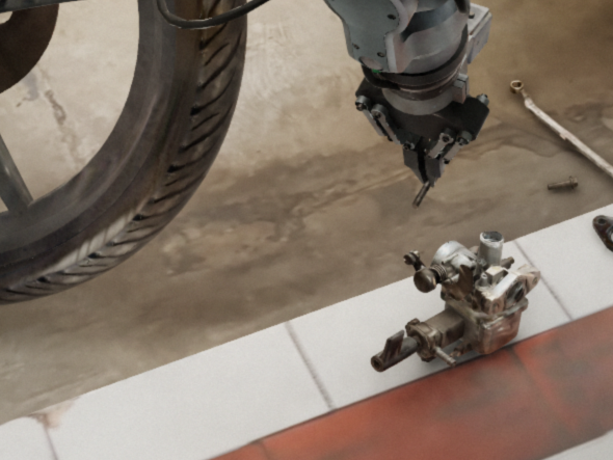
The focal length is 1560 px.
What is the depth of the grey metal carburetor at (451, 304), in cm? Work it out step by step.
Real size: about 8.3 cm
Opposite edges: (437, 250), (464, 353)
Apparent size = sqrt((464 - 437)^2 + (353 - 250)^2) = 106 px
Distance = focal length * real size / apparent size = 1560 * 8.3 / 106 = 122.2 cm
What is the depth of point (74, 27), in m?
1.594
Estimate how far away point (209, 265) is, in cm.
135.7
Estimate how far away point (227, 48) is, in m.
1.142
